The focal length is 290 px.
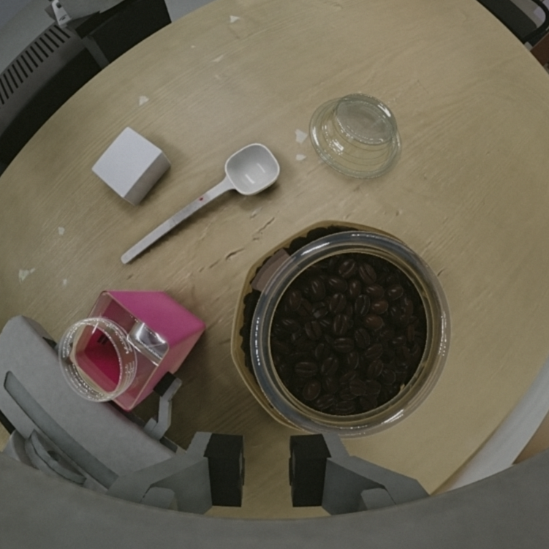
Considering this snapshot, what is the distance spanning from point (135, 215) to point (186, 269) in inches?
3.04

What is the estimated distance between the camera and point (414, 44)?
28.1 cm

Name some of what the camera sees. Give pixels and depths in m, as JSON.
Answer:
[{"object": "glass jar lid", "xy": [357, 137], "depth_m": 0.221}, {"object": "coffee bean", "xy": [316, 294], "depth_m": 0.128}, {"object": "pink container", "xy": [162, 342], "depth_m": 0.151}, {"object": "white spoon", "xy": [251, 161], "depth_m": 0.257}]

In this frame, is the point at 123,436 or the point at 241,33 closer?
the point at 123,436

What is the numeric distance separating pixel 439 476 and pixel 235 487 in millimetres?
335

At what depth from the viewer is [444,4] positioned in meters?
0.294

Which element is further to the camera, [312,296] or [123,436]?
[123,436]

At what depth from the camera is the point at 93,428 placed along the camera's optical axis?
0.151 m

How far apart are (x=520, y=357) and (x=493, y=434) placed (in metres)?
0.104

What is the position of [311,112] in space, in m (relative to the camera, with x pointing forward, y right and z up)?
(0.268, 0.039, 0.169)

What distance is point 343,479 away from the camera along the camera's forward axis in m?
0.057

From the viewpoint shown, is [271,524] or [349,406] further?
[349,406]

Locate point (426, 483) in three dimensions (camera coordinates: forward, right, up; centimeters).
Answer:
(24.6, 18.0, -24.9)

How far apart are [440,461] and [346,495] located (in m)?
0.309

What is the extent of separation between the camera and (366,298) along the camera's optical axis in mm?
128

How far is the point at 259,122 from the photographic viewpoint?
10.48 inches

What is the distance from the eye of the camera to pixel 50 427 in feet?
0.468

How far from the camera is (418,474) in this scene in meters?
0.247
